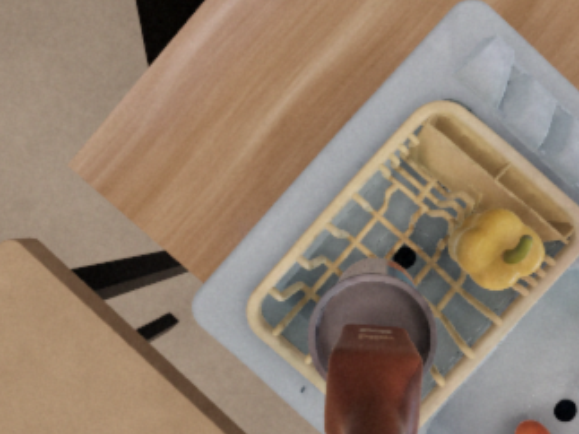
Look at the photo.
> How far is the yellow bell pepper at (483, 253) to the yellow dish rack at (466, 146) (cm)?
~7.7 centimeters
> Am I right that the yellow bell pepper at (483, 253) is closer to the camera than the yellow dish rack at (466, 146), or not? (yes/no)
yes
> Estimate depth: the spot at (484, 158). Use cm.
~22.6 centimeters
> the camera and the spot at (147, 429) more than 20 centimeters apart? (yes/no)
yes
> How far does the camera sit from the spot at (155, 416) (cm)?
~39.3 centimeters
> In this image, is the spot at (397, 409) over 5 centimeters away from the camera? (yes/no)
yes
